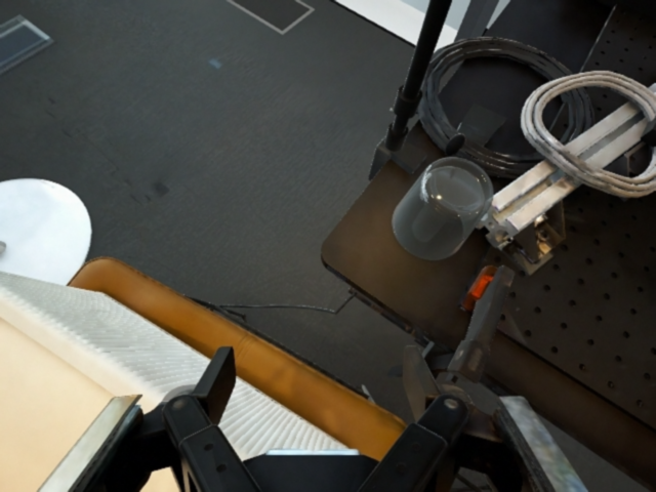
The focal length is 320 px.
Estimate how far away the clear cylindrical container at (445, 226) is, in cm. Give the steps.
Physical size ≈ 9.8 cm
Opposite edges: (409, 252), (475, 164)
Size in pixels = √((475 − 409)² + (252 − 164)²) = 110 px
Distance = focal length × physical size / size in pixels = 320 × 9.8 / 110 = 28.5 cm
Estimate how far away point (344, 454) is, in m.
0.10
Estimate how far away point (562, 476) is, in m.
0.09
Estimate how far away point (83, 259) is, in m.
1.14
